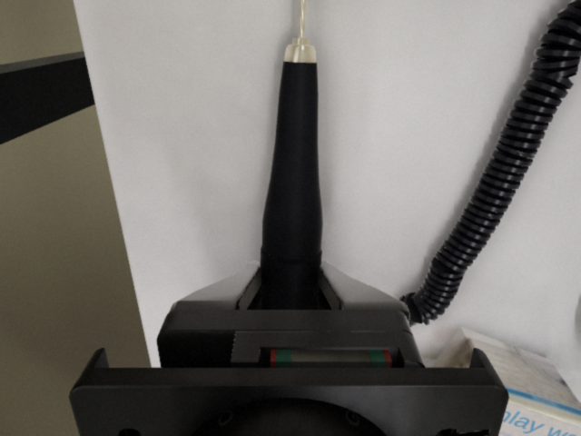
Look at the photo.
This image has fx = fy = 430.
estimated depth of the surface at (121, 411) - 99 mm
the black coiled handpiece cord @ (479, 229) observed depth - 184 mm
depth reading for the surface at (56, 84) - 366 mm
